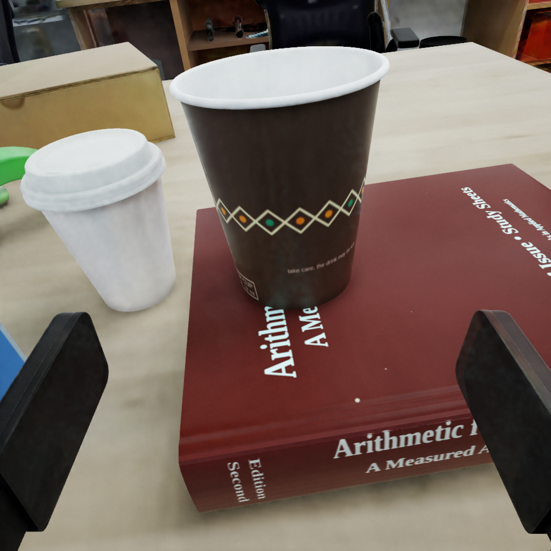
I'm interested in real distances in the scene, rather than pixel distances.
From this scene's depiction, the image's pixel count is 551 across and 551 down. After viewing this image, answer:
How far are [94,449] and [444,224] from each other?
0.23 m

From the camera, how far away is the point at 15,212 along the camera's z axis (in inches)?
16.33

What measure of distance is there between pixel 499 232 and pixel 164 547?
23.7cm

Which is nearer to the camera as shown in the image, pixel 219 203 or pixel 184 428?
pixel 184 428

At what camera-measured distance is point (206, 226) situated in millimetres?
286

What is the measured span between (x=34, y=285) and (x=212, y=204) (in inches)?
6.40

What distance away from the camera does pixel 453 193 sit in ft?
0.94

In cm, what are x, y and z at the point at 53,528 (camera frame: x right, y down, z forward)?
(-9.6, 10.9, 17.8)

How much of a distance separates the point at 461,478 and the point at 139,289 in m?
0.21

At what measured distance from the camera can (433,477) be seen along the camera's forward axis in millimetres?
179

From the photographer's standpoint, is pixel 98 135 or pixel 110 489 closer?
pixel 110 489

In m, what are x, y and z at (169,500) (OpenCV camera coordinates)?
(-0.047, 0.099, 0.182)

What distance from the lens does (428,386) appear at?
16.7 cm

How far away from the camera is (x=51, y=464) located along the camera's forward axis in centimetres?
7.6

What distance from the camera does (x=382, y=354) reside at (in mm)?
182

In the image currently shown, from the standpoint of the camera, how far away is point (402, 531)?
164 mm

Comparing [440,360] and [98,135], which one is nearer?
[440,360]

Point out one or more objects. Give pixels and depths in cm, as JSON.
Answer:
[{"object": "brown paper cup", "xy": [291, 103], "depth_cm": 13.6}]
